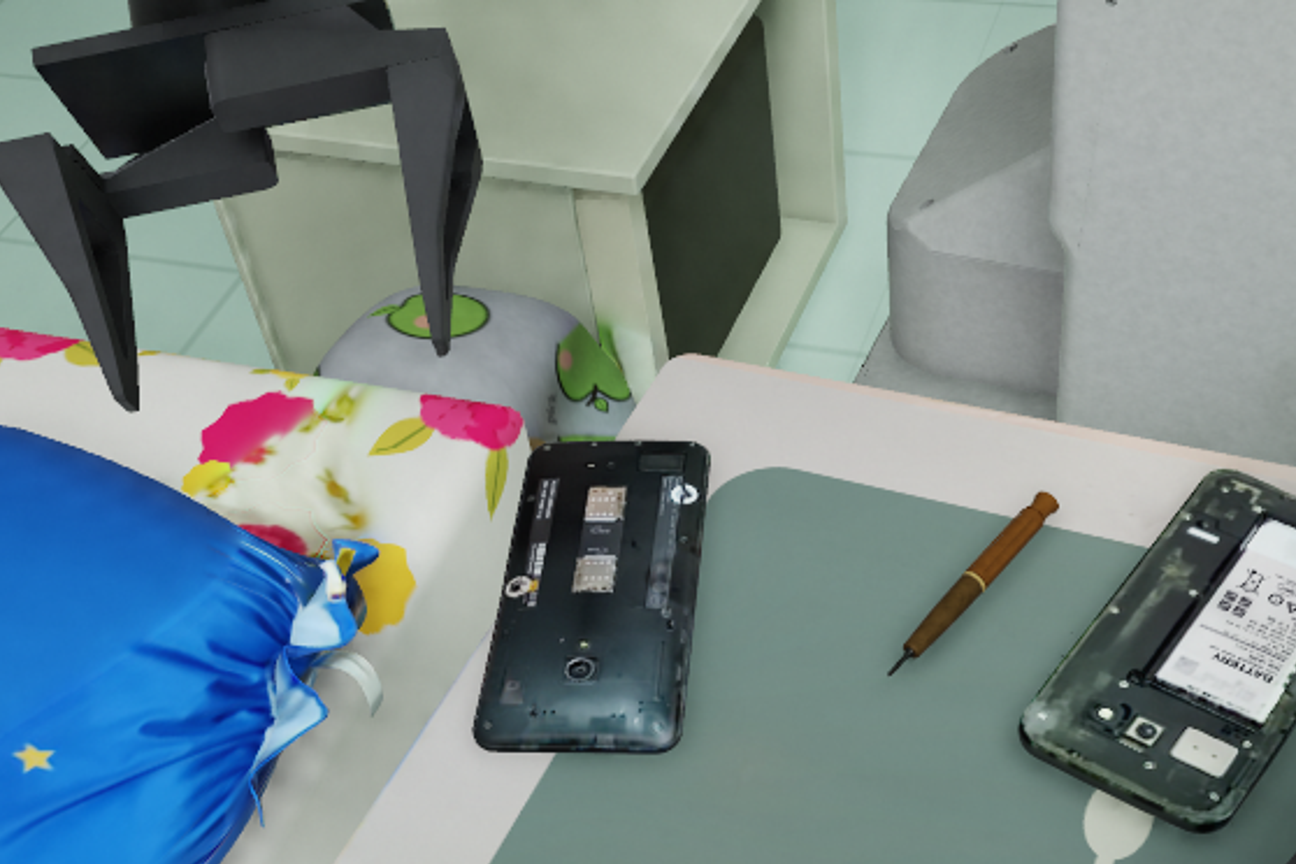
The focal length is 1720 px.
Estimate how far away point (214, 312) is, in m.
1.710
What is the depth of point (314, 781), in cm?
79.7
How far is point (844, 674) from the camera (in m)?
0.582
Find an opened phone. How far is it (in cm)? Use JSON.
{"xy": [1206, 656], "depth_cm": 55.5}
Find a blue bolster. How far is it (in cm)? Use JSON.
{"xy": [22, 728], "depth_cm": 66.2}
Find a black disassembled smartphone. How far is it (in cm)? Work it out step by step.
Location: (623, 577)
Edge pixels: (501, 587), (696, 607)
Size in the image = √((696 - 501)² + (607 - 587)²) = 196 px
Real size ≈ 7.2 cm
Distance = focal length · real size / size in the image = 1720 · 7.2 / 196 = 63.2 cm
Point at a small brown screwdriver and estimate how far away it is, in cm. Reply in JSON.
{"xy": [1034, 512], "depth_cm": 60.8}
